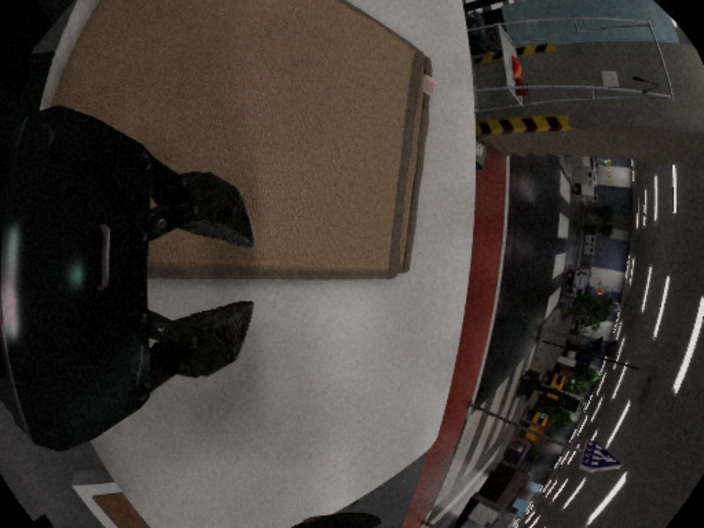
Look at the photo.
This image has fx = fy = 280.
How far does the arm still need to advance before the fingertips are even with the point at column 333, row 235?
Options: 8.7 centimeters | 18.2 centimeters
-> 8.7 centimeters
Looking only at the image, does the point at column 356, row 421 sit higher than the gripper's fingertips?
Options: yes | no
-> no
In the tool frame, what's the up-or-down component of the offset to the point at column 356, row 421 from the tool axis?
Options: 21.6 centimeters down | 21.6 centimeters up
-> 21.6 centimeters down
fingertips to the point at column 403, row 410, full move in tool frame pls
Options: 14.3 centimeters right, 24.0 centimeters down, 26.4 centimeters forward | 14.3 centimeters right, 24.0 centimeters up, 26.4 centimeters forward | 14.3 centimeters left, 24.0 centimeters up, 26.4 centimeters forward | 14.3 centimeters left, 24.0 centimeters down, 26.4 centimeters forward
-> 14.3 centimeters right, 24.0 centimeters down, 26.4 centimeters forward
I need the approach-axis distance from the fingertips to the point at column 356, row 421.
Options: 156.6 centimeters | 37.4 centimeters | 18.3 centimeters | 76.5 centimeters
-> 18.3 centimeters
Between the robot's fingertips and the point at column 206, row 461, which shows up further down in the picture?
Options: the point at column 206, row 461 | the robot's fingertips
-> the point at column 206, row 461
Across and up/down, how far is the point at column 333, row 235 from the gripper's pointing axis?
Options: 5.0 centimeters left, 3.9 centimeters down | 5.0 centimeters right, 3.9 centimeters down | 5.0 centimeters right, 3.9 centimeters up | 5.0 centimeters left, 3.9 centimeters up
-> 5.0 centimeters right, 3.9 centimeters up
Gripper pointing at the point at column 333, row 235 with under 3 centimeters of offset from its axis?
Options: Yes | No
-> No
